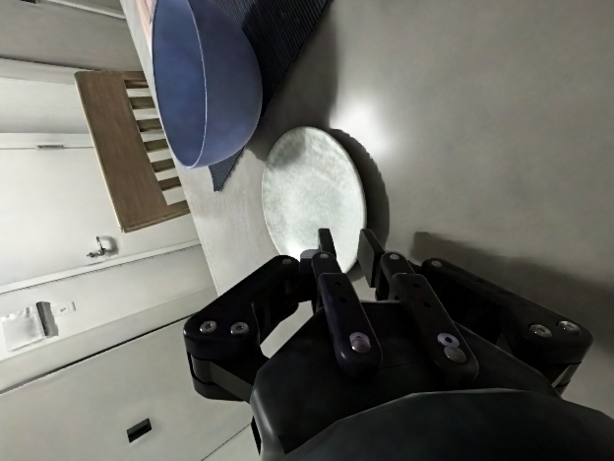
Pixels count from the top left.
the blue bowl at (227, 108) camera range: 206 mm
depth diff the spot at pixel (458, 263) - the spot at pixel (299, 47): -54 mm
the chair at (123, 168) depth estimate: 579 mm
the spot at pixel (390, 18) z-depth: 153 mm
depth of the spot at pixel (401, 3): 146 mm
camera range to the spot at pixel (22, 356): 1121 mm
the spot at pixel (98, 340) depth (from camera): 1277 mm
